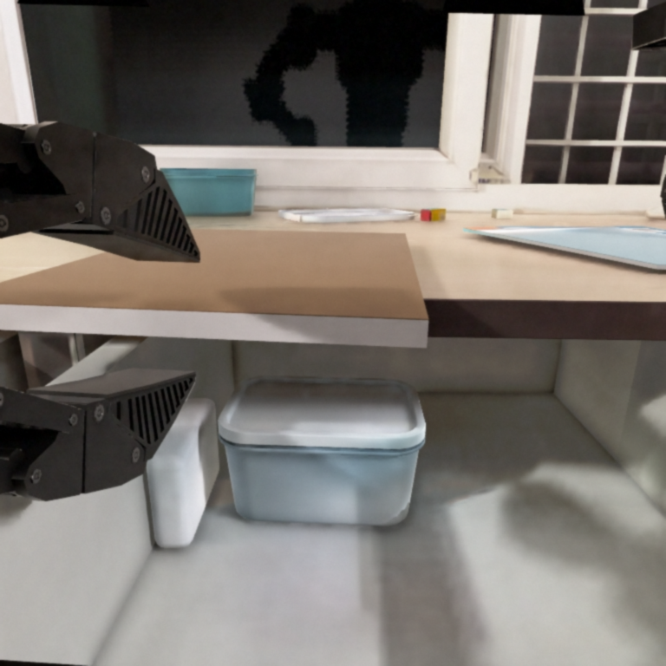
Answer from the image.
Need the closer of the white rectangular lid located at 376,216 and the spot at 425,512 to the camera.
the spot at 425,512
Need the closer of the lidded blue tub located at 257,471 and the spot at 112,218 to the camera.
the spot at 112,218
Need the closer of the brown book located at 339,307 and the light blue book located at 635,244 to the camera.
the brown book
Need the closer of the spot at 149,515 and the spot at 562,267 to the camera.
the spot at 149,515
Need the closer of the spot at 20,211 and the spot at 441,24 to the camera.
the spot at 20,211
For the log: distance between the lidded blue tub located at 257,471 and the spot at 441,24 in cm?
about 73.5 cm
